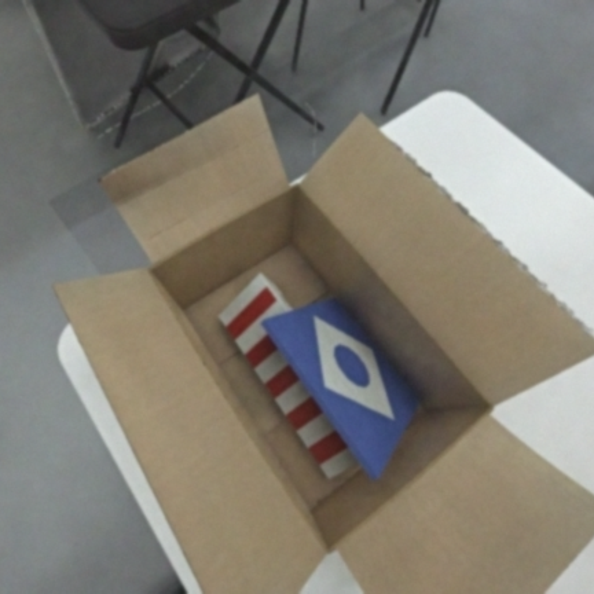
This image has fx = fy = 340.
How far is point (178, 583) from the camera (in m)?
0.779
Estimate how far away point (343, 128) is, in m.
1.477
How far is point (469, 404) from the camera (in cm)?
24.7
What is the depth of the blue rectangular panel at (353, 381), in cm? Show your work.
Physical span ≈ 12.5 cm
Endpoints: (301, 308), (397, 443)
Apparent span = √((397 - 301)² + (443 - 308)²) = 166 px
Depth = focal length · physical span / apparent span = 340 · 12.5 / 166 = 25.6 cm
